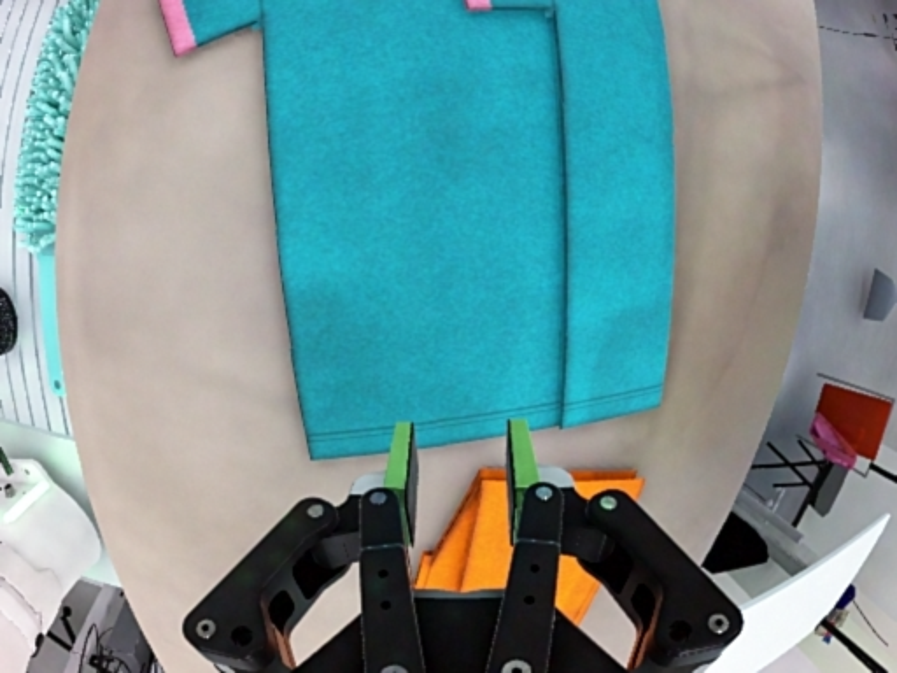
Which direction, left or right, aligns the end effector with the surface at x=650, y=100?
right
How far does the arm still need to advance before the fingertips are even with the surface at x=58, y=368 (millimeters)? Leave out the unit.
111
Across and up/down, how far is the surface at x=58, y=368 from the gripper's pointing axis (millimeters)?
left 404, down 46
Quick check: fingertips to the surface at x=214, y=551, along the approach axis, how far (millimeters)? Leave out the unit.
27
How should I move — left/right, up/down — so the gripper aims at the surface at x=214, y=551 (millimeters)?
left 181, down 144
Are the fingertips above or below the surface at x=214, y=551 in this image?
above
